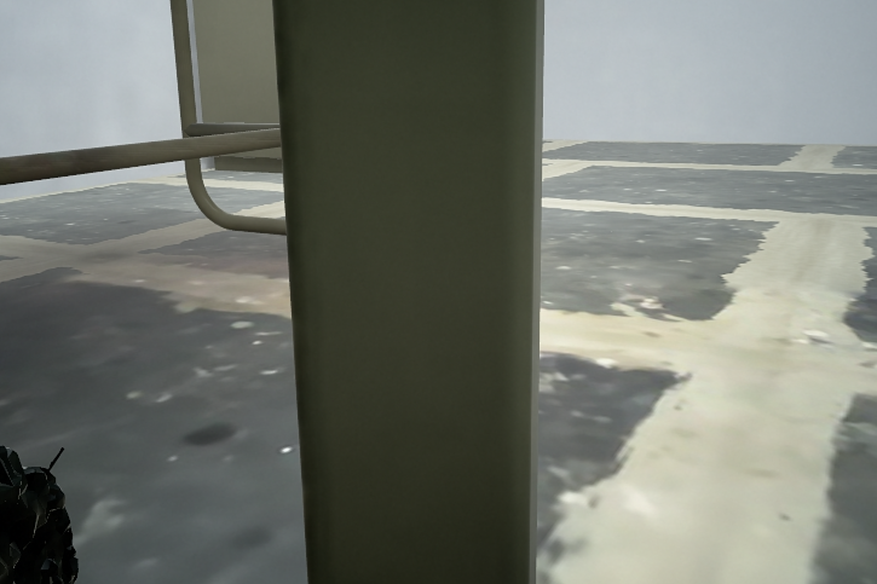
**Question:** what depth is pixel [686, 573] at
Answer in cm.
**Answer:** 36.9 centimetres.

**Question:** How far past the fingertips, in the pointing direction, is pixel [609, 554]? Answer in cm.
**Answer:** 27.0 centimetres.

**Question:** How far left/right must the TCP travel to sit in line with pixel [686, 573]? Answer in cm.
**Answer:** Right 12.1 centimetres.

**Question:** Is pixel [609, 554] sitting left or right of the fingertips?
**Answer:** Right.

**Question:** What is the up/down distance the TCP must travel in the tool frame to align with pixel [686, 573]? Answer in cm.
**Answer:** Down 17.9 centimetres.

